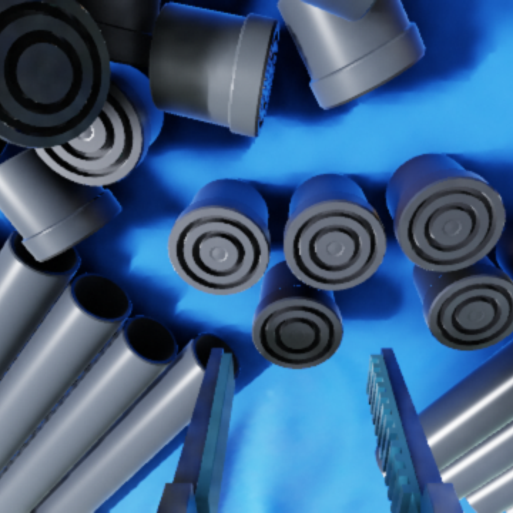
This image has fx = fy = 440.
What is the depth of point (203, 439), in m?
0.112
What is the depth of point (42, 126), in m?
0.097
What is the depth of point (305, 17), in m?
0.112
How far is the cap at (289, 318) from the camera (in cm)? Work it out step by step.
Actual span ≈ 3.4 cm
Opposite edges: (259, 299), (337, 350)
Apparent span = sqrt((337 - 259)^2 + (350 - 299)^2) = 93 px
Distance = focal length * actual span / apparent span = 440 * 3.4 / 93 = 16.1 cm
